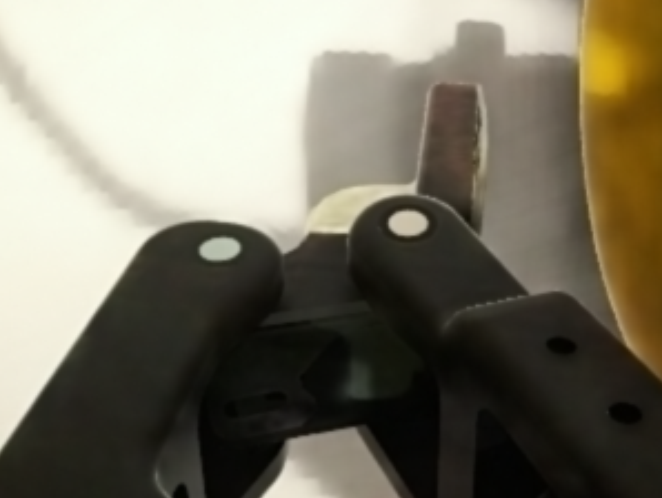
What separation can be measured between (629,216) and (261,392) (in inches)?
3.42

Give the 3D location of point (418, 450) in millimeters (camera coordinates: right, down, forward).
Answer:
(9, 21, 125)

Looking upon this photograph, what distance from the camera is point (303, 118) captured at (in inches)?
8.67

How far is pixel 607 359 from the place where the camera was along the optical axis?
93 millimetres

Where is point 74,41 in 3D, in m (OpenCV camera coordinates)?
(-0.047, -0.038, 0.218)

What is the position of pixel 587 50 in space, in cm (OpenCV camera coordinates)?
(4.0, -3.1, 18.0)

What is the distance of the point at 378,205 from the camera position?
0.403 feet

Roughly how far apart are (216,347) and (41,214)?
0.460 feet

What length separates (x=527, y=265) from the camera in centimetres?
23.1

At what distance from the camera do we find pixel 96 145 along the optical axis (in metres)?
0.229

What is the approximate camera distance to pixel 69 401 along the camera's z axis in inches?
3.85

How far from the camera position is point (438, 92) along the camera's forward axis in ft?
0.507

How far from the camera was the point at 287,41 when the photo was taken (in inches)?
8.35

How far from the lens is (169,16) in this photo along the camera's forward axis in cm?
21.3
